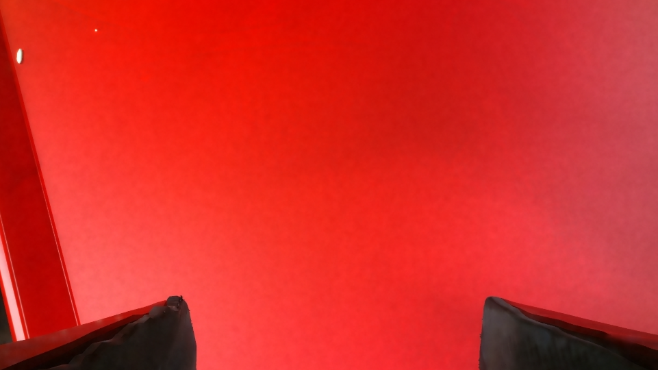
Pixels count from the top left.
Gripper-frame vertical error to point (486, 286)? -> down: 0.040 meters
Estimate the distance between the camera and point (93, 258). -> 0.191 meters
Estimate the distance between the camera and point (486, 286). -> 0.193 meters
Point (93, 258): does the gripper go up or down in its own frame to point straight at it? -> down
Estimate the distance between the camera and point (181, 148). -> 0.201 meters
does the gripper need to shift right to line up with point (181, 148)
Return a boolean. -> false
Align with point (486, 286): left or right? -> right
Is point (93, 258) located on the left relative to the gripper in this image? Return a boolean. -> true
